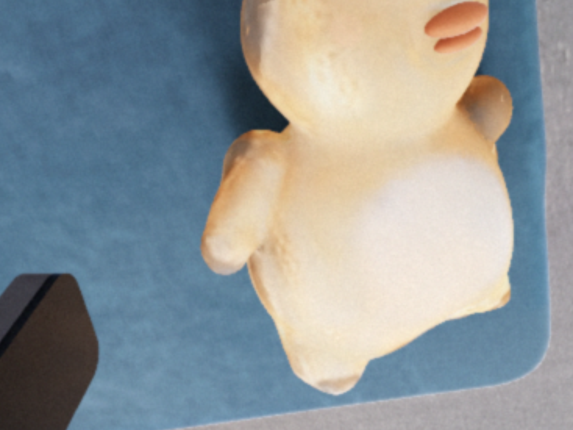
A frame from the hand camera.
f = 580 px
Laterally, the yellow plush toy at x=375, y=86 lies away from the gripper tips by 7mm to the right.
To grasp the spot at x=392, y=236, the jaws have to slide right.
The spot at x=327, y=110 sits 107mm from the gripper's fingertips.
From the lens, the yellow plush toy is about 190mm away.
